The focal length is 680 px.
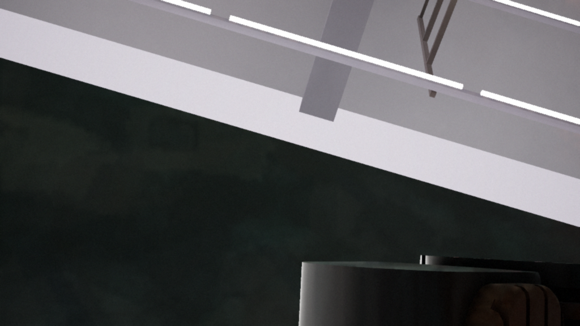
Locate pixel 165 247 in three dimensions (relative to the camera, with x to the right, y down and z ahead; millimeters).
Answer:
(-75, 51, 413)

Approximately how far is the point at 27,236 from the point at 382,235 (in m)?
0.24

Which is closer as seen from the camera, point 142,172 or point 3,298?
point 3,298

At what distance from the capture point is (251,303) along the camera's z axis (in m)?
0.39

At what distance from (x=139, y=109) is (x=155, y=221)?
0.476 ft

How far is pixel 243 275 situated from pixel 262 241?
0.04 metres

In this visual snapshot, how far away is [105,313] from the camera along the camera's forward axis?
0.35m

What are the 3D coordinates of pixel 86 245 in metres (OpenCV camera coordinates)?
(-0.118, 0.048, 0.396)

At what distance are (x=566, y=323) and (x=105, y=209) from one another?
385mm

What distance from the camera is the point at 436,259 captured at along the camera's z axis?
68 millimetres

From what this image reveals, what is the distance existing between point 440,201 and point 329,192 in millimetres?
97

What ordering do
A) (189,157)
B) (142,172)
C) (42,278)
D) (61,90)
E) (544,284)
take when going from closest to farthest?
(544,284)
(42,278)
(142,172)
(189,157)
(61,90)

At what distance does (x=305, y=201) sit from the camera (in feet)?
1.63

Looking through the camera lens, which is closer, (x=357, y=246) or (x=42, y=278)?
(x=42, y=278)

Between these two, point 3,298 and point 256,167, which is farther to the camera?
point 256,167

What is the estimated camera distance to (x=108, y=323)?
350 millimetres

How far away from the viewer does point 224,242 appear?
43.2 cm

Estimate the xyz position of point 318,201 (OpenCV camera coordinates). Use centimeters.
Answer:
(2.1, 2.8, 50.1)

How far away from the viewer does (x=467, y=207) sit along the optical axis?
0.55m

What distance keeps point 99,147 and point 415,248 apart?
235mm

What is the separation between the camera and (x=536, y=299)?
0.05m

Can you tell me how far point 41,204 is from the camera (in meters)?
0.42

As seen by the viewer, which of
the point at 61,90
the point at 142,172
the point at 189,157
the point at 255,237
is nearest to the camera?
the point at 255,237
